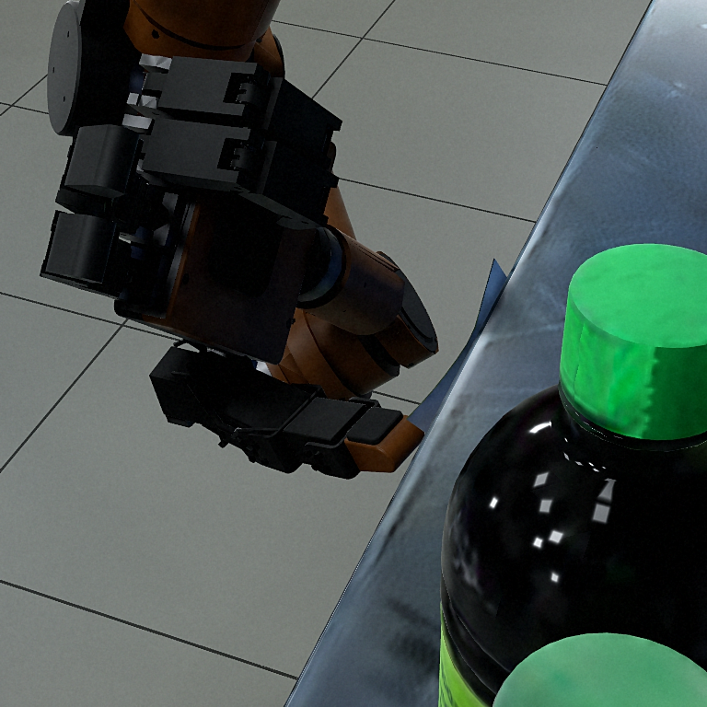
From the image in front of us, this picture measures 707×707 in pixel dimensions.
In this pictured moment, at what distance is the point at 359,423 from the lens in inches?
25.98

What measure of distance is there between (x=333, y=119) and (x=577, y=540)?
0.453m

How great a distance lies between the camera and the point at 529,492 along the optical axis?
0.829ft

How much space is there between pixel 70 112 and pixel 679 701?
897 millimetres

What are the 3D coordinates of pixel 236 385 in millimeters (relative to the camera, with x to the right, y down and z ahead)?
(-60, 16, 724)

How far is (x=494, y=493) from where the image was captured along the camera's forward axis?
259mm

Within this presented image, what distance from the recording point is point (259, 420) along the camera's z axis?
703 mm

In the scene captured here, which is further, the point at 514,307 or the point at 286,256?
the point at 286,256

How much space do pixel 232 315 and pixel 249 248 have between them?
3.5cm

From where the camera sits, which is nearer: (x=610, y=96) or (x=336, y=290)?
(x=610, y=96)

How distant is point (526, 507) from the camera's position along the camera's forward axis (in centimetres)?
25.2

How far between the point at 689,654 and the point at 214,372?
498mm

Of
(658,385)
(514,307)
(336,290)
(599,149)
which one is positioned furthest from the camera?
(336,290)

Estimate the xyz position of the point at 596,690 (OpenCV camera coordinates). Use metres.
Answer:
(0.029, 0.041, 0.172)

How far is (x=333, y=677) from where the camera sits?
0.411m

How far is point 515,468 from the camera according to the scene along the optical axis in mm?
257

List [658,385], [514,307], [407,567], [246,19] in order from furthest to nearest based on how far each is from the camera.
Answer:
[246,19]
[514,307]
[407,567]
[658,385]

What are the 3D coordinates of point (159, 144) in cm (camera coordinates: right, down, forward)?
(-8.8, -9.5, 64.4)

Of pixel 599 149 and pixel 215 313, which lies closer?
pixel 599 149

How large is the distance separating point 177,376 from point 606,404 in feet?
1.666

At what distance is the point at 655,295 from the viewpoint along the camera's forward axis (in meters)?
0.238

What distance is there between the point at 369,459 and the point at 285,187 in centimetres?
13.0

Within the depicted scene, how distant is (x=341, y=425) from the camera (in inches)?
26.33
